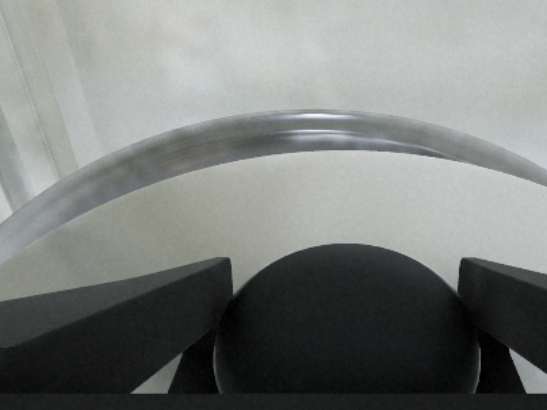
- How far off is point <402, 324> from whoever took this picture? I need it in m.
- Roughly 0.100 metres.
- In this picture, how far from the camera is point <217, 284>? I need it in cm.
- Roughly 10.8 centimetres.
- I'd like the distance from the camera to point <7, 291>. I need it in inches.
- Roughly 6.7 inches.
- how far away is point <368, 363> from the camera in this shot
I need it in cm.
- Roughly 9.5 centimetres.
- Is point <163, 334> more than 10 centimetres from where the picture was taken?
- No.
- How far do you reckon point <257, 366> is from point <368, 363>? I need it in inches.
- Roughly 0.6 inches.
